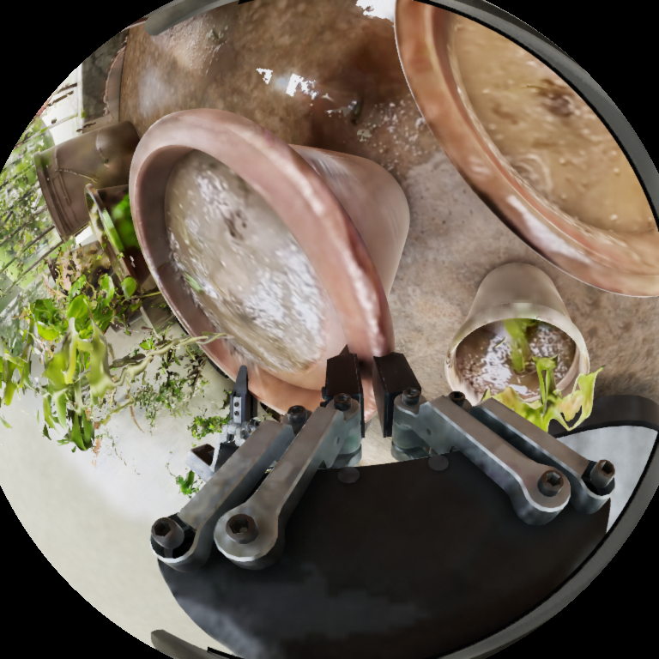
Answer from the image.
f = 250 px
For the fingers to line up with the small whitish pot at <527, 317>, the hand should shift 12.1cm right.
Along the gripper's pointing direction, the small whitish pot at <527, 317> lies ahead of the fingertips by 0.8cm.
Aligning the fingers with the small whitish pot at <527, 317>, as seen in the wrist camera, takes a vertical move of 1.6cm up.
